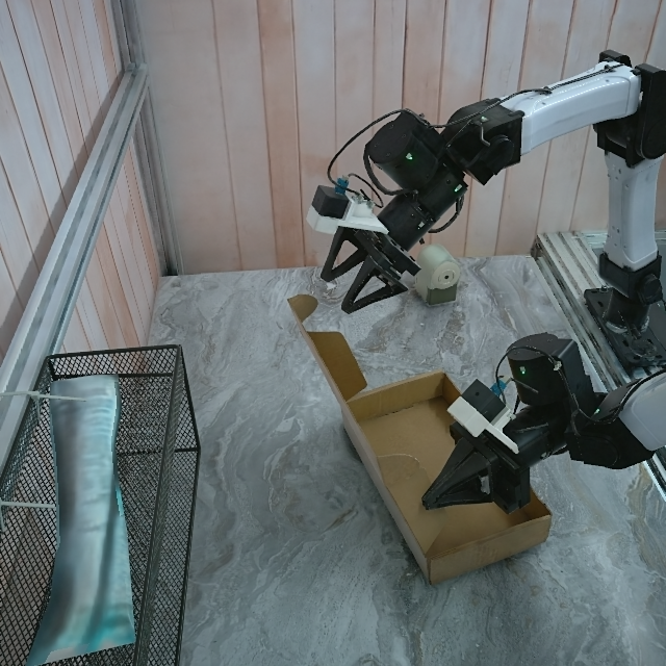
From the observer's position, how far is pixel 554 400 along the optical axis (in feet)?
2.61

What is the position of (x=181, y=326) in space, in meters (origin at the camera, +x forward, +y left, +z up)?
(1.262, 0.257, 0.011)

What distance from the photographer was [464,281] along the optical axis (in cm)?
135.8

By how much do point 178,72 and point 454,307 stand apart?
0.61 m

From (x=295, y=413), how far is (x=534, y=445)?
401 mm

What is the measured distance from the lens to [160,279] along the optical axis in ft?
4.52

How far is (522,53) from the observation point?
4.181ft

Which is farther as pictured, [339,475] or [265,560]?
[339,475]

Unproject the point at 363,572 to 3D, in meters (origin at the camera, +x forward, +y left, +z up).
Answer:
(0.881, -0.036, -0.285)

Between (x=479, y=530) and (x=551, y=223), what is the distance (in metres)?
0.77

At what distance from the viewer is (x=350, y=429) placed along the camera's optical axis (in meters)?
1.02

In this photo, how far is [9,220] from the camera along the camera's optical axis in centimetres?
70.0

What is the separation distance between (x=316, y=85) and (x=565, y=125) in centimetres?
51.9

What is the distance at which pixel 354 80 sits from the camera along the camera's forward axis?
4.187ft

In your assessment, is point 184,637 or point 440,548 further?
point 440,548

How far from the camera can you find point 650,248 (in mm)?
1099

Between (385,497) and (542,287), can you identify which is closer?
(385,497)
